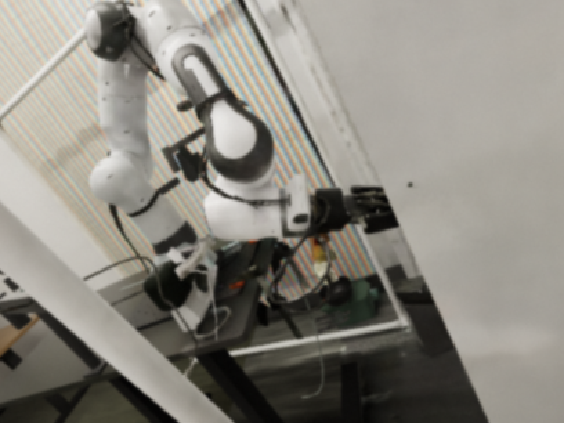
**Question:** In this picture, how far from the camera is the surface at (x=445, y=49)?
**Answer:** Approximately 39 centimetres

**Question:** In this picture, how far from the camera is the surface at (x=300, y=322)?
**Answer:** Approximately 210 centimetres

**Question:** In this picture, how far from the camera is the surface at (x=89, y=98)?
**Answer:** Approximately 171 centimetres

